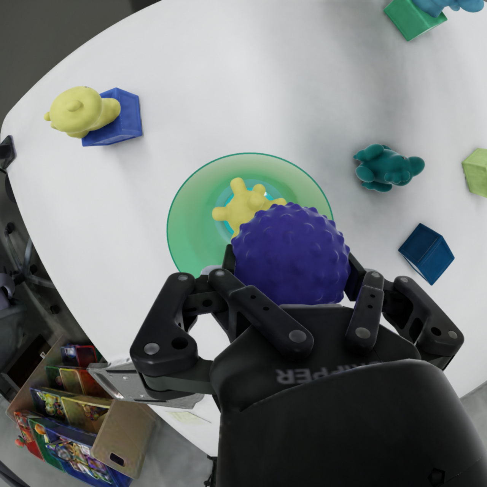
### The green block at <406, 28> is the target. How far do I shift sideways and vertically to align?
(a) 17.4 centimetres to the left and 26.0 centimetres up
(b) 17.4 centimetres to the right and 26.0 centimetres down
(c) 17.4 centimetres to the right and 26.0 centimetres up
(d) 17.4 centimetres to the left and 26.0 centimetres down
(c)

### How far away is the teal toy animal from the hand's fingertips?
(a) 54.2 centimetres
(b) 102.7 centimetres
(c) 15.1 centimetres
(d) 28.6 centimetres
(c)

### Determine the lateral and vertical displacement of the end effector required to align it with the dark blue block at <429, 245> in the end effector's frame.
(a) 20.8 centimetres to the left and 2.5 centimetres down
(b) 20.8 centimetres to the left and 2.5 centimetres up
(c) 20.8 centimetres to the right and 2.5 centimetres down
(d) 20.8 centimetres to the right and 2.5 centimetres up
(c)

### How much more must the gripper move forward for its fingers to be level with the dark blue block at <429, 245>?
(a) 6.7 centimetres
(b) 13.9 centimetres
(a)

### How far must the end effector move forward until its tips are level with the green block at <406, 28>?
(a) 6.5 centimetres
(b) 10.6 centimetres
(b)

